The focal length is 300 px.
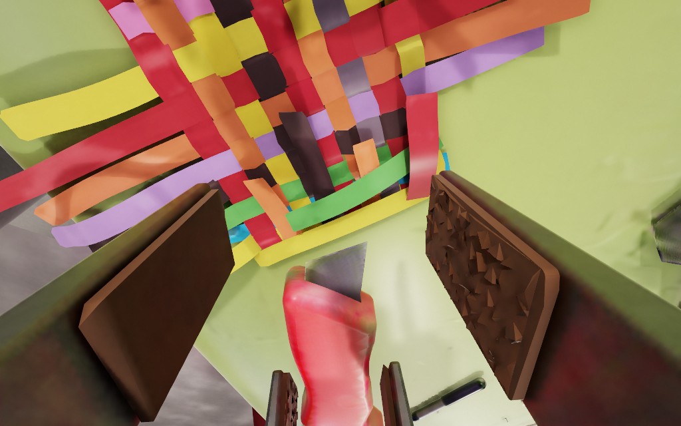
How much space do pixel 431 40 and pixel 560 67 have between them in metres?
0.069

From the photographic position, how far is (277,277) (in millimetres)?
229

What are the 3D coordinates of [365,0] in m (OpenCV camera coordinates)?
(0.010, -0.087, 0.122)

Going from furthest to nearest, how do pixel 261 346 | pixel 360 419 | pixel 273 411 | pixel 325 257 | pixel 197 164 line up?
pixel 261 346
pixel 197 164
pixel 360 419
pixel 273 411
pixel 325 257

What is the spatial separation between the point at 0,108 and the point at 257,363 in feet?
0.894

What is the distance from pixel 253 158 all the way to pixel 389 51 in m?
0.087

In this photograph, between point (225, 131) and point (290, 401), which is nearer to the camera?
point (290, 401)

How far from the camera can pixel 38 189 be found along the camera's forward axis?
0.168 metres

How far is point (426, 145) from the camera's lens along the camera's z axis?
14.7 cm

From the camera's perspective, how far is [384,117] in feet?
0.508

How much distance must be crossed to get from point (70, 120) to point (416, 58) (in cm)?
16.4

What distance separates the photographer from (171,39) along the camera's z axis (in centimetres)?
12.7

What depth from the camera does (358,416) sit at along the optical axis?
0.456ft

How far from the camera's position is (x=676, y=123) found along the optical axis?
167 millimetres

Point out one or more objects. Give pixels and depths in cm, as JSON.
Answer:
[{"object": "red utility knife", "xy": [346, 341], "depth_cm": 9.9}]

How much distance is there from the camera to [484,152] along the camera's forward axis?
17.2cm

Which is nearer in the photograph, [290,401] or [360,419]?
[290,401]

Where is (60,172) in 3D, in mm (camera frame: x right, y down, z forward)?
(-151, -22, 161)
